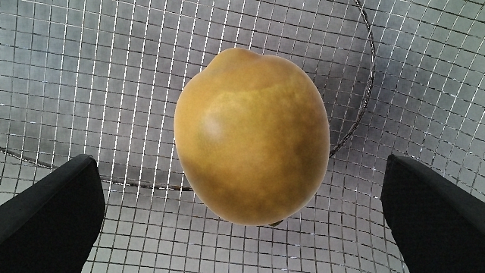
which way to nudge the arm for the silver wire mesh basket near [11, 154], left or right
Use a full sentence.
=> To bring the tool in line with the silver wire mesh basket near [11, 154], nudge it left.
which way to nudge the arm for the surface at [467, 132], left or right
Use a full sentence.
=> To bring the tool in line with the surface at [467, 132], nudge it right.
which way to nudge the arm for the surface at [46, 14], left or right
Use a full sentence.
=> To bring the tool in line with the surface at [46, 14], nudge it left.
which way to nudge the arm for the surface at [54, 31], left or right
Use a full sentence.
=> To bring the tool in line with the surface at [54, 31], nudge it left.
